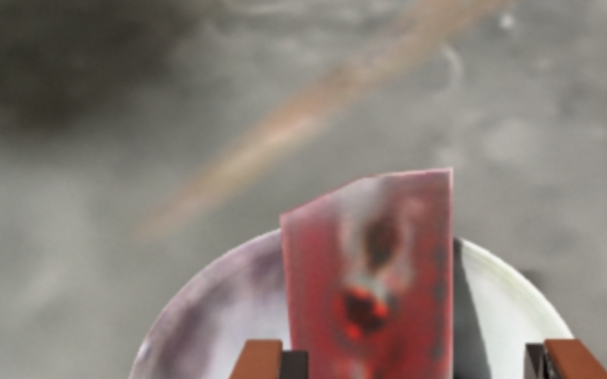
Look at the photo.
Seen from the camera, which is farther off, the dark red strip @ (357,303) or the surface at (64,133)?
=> the surface at (64,133)
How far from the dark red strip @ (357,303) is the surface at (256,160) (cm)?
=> 7.9 cm
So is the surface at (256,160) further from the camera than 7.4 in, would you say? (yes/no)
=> yes
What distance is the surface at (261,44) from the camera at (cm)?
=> 32.6 cm
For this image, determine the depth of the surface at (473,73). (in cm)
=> 31.8 cm
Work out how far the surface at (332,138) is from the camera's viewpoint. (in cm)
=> 30.7 cm
